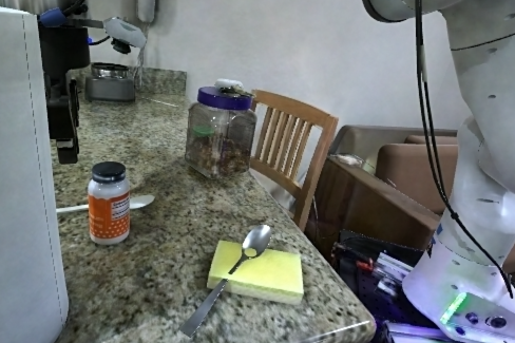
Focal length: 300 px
Q1. How wide is the clear jar near [212, 148], so I know how far to open the claw, in m? Roughly is fine.
A1. 0.14

Q2. How far does the grey kitchen appliance near [106, 80] lie from the point of view of this shot, in m? Roughly is fine.
A2. 1.01

Q3. How far back from the lens is the metal spoon near [263, 233], in m? Roughly is fine.
A3. 0.42

Q4. Can you estimate how far the clear jar near [212, 148] is from the yellow sponge near [286, 287], in m? Roughly is fine.
A4. 0.32

